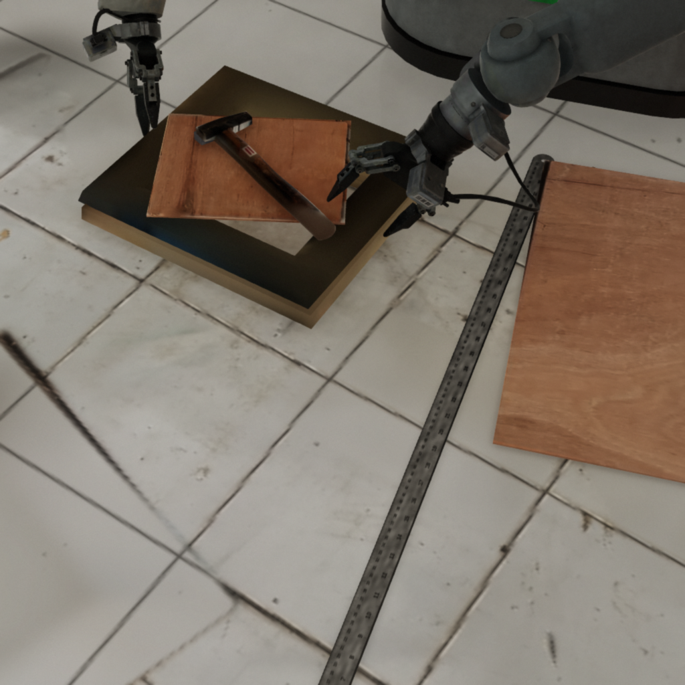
Along the viewing direction, how far away is the long metal ruler at (x=423, y=474)? No need to be exact. Write numbers in words.
One hundred forty-four centimetres.
Along the viewing direction, how far away is pixel (x=153, y=136)? No need to be exact. Write numbers in words.
One hundred seventy-four centimetres.
Along the viewing direction, how far away is the hammer at (x=262, y=176)? No need to be exact. Write numbers in words.
One hundred sixty-three centimetres.
Along the viewing direction, how far away is pixel (x=599, y=61)? No need to be exact. Write numbers in words.
One hundred forty-six centimetres.
Along the viewing direction, how far away is pixel (x=310, y=320)? No need to be exact. Write numbers in words.
One hundred fifty-five centimetres.
Along the viewing direction, how far away is pixel (x=619, y=255)? No need to be exact. Write numbers in words.
One hundred sixty-six centimetres.
Depth to pixel (x=665, y=470), please. No need to be exact. Write numbers in words.
One hundred forty-four centimetres.
